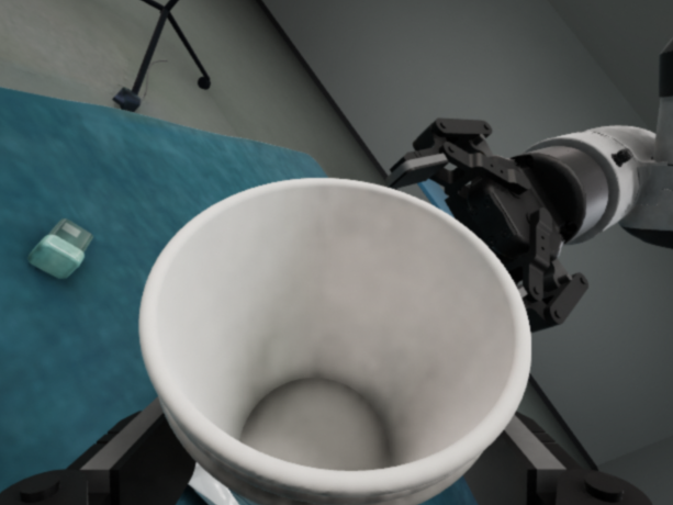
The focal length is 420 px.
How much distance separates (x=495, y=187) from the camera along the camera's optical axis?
0.273 metres

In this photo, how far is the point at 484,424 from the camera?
64 millimetres

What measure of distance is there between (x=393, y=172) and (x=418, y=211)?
146 mm

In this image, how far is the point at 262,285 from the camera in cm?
11.9

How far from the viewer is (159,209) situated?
0.401 metres

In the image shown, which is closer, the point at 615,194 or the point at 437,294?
the point at 437,294

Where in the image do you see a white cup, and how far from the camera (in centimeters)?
(391,362), 13.4 centimeters

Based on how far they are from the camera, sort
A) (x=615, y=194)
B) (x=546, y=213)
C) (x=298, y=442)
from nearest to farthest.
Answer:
(x=298, y=442), (x=546, y=213), (x=615, y=194)

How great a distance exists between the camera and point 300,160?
2.823 ft

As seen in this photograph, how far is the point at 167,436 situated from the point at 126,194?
1.107ft

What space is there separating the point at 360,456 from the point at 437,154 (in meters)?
0.189

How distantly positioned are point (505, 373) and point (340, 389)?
8.9cm

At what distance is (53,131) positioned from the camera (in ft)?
1.147

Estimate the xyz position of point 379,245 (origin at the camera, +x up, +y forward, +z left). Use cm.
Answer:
(0.2, 11.5, -1.2)

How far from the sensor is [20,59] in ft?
4.819

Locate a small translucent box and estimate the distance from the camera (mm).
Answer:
(70,250), 267 mm

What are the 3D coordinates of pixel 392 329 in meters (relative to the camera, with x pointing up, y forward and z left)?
(-0.024, 0.128, -0.017)

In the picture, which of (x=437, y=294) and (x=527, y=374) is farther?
(x=437, y=294)

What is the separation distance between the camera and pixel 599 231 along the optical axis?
1.046 feet
